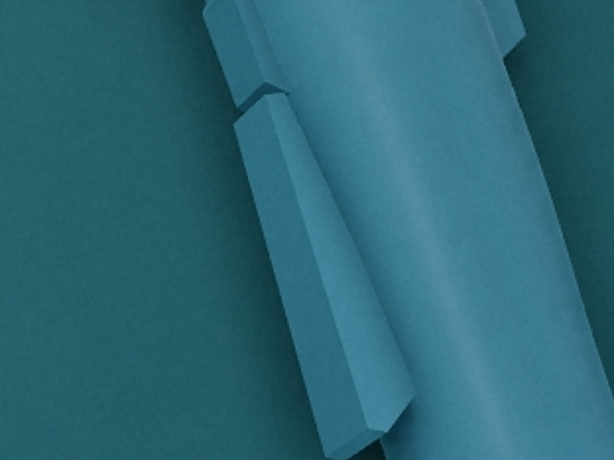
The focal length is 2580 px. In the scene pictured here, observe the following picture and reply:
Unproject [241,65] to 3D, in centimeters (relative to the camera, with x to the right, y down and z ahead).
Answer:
(-0.9, -2.2, 33.8)

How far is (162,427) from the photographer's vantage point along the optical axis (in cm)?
34.2

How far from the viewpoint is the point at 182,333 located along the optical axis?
0.347m

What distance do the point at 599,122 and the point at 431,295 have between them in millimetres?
61

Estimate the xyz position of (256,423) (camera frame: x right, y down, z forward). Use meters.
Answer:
(-0.007, 0.026, 0.345)

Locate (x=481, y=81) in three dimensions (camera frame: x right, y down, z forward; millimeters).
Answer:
(23, -19, 336)

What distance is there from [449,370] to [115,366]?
0.048 meters

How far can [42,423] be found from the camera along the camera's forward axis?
0.338m

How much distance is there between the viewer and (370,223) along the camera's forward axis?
0.329 metres

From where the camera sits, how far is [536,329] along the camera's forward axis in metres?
0.325

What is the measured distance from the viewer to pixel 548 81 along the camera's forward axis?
375mm

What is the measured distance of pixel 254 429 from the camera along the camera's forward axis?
0.345 m

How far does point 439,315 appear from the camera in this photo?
1.064 ft

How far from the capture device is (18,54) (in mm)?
356
